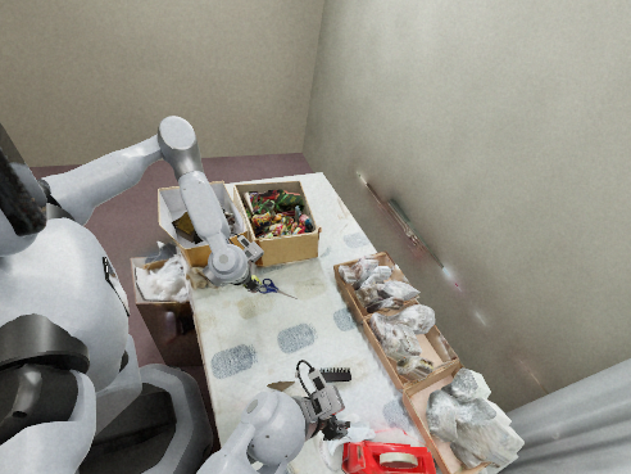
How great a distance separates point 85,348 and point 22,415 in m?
0.113

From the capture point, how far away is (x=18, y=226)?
0.402 m

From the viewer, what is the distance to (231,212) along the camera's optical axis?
4.250 feet

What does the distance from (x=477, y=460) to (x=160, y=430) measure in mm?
1065

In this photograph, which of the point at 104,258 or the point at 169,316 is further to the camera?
the point at 169,316

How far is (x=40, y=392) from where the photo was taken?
384 millimetres

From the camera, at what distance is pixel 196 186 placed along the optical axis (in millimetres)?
748

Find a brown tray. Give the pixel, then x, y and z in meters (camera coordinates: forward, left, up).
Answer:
(431,383), at (0.963, -0.370, -0.467)

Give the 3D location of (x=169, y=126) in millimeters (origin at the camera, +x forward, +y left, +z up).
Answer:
(763, 364, 275)

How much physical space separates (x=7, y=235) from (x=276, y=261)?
0.836 meters

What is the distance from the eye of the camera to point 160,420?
43.24 inches

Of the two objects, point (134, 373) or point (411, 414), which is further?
point (411, 414)

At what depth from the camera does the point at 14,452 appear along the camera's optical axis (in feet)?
1.136

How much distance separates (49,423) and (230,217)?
917 millimetres

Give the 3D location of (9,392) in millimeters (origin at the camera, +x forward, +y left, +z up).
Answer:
(374, 379, -193)

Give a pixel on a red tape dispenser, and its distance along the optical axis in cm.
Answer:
(357,464), 72.7 cm

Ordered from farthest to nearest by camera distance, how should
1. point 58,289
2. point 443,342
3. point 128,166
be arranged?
point 443,342 → point 128,166 → point 58,289

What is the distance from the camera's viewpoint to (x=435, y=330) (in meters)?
1.053

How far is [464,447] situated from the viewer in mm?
821
